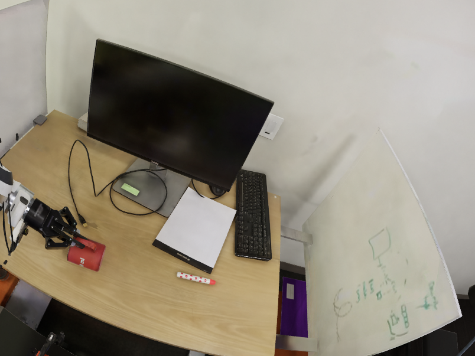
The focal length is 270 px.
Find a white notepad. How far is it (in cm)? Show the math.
Position in the image: (183, 230)
Edges: (170, 216), (223, 242)
Size in pixels = sqrt((223 - 170)**2 + (242 - 216)**2) = 59 px
Physical size ~ 21.3 cm
Depth = focal length * physical size / size in pixels = 270 * 21.3 / 59 = 97.5 cm
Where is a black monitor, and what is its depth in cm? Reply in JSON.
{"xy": [169, 128], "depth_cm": 78.0}
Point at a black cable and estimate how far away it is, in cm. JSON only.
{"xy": [81, 219], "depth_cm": 77.2}
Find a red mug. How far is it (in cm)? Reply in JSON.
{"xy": [91, 251], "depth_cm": 62.6}
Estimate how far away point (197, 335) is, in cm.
63.9
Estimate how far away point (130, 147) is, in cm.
84.2
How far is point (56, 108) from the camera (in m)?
1.232
